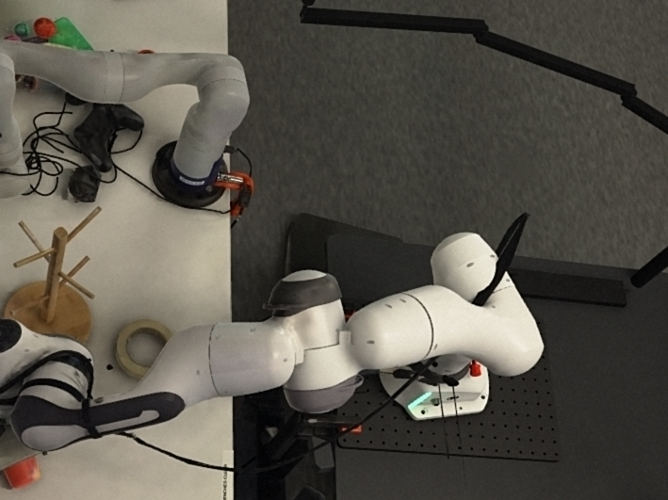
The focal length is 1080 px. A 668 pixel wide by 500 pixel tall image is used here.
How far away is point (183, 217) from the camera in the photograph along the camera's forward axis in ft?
7.164

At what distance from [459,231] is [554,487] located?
4.531 ft

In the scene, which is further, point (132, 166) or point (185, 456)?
point (132, 166)

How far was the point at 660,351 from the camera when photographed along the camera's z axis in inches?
91.37

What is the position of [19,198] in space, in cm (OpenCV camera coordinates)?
(-61.7, -10.2, 209.2)

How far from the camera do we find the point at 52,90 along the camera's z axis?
7.318ft

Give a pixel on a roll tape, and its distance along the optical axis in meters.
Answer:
(130,365), 1.971 meters

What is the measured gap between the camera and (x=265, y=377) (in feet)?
5.073

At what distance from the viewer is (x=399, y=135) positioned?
348.4 centimetres

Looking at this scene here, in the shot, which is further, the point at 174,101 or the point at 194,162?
the point at 174,101

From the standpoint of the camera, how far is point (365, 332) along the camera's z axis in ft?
5.223

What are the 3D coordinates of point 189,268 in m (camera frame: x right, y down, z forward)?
(-0.286, 0.037, 2.134)

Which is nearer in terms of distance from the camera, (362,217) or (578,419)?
(578,419)

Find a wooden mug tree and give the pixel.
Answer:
(62, 315)

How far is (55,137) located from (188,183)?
0.290 meters

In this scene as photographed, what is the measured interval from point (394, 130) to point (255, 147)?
47.9cm

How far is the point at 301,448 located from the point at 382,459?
0.518 metres

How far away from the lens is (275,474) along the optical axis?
2681 millimetres

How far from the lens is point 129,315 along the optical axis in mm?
2047
